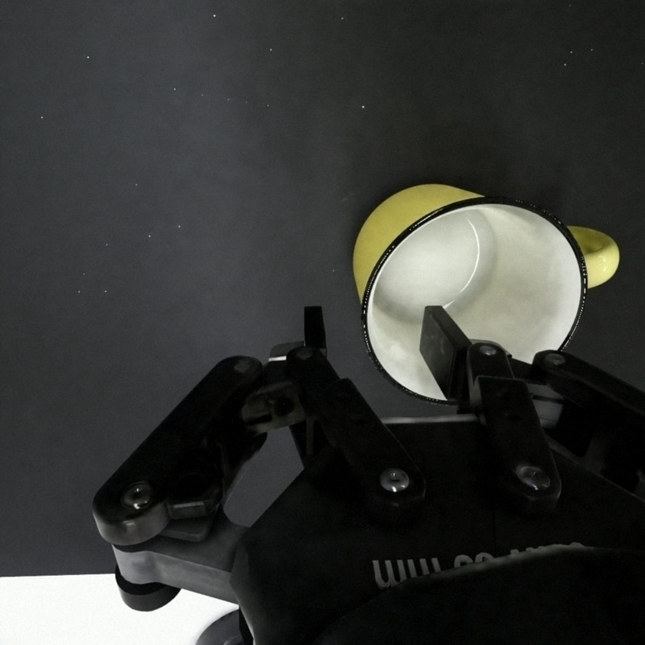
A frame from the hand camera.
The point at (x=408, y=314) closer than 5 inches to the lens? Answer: nope
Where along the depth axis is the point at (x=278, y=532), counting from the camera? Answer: 2.9 inches
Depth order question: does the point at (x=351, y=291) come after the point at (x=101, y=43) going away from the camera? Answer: yep
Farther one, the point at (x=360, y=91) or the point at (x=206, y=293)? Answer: the point at (x=206, y=293)
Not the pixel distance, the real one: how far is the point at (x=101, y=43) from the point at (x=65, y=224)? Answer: 3.7 inches
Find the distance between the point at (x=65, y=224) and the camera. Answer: 9.4 inches
